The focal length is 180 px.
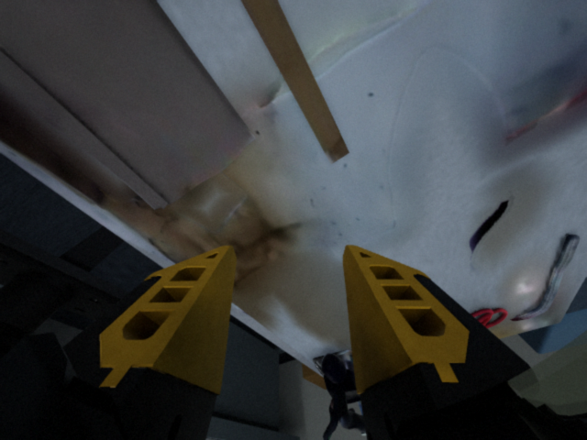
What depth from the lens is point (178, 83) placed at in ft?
0.534

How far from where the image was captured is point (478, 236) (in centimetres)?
28.7

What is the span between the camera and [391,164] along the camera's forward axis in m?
0.215

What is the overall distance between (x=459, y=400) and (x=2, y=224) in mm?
2045

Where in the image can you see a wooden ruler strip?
[308, 93]

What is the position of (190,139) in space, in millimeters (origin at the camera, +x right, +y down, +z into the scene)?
(-107, -83, 188)

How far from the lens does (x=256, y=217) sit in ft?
0.803

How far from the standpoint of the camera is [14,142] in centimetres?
18.1

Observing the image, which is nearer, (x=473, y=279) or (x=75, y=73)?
(x=75, y=73)

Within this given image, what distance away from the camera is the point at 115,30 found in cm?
14.3

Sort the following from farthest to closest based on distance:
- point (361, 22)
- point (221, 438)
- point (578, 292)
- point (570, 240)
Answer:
1. point (221, 438)
2. point (578, 292)
3. point (570, 240)
4. point (361, 22)

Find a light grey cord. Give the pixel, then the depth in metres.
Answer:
[569, 251], 0.302 metres

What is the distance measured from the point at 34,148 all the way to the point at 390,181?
38.9 centimetres

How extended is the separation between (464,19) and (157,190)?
1.108ft

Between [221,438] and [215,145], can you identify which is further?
[221,438]

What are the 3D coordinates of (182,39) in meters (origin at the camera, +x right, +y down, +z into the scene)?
(-0.091, -0.147, 0.148)

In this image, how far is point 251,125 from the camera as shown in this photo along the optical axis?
185 mm

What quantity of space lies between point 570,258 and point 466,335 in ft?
1.645

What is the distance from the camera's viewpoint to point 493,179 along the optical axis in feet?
0.767

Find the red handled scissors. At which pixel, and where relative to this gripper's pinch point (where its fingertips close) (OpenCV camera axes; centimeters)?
[484, 320], offset (45.3, 22.0, 32.5)
